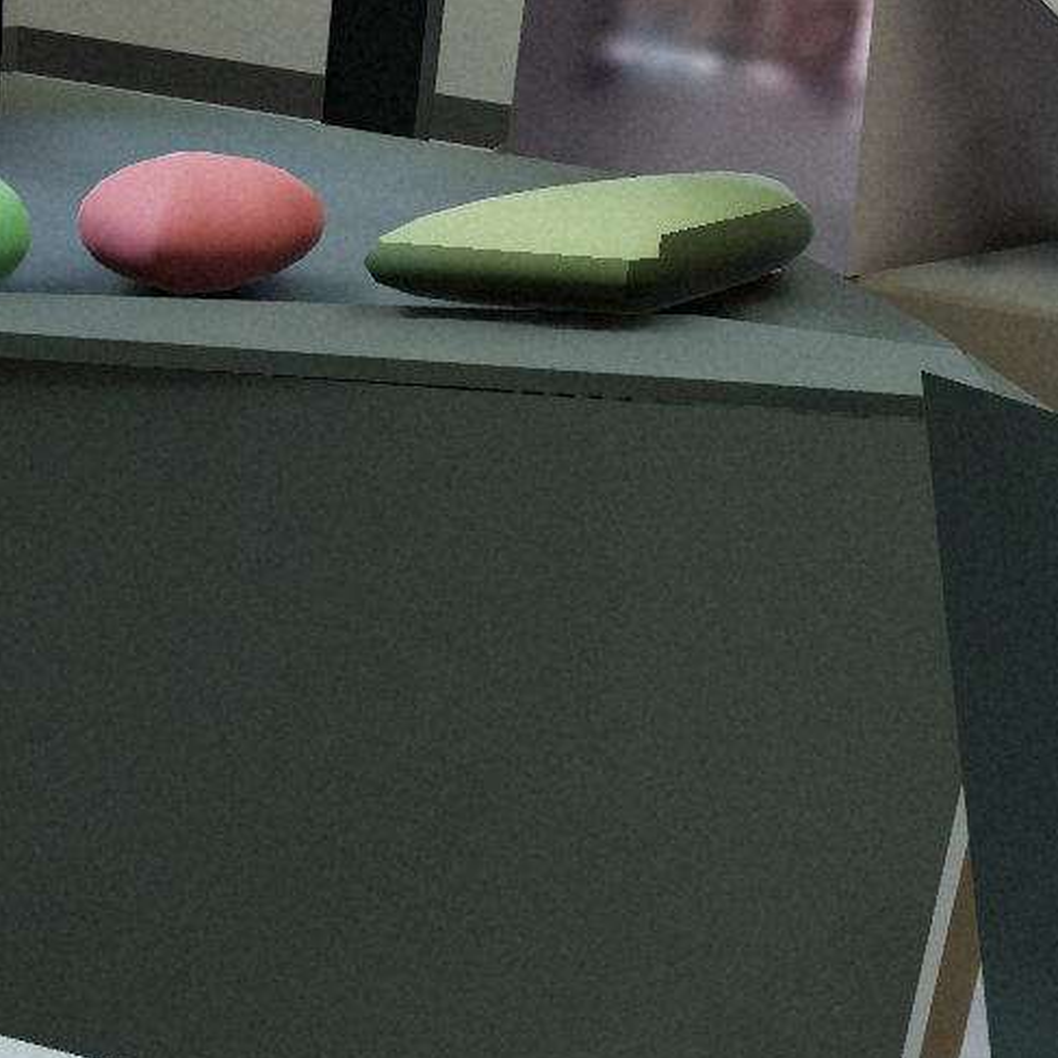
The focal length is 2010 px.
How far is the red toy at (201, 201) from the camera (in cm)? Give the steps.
True size ≈ 3.0 cm
Opposite edges: (201, 152), (201, 292)
Size in pixels = 292 - 152 = 140 px
Depth = focal length * true size / size in pixels = 2010 * 3.0 / 140 = 43.1 cm
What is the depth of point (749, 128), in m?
0.822
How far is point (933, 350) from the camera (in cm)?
46.7
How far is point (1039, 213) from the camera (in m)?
0.976
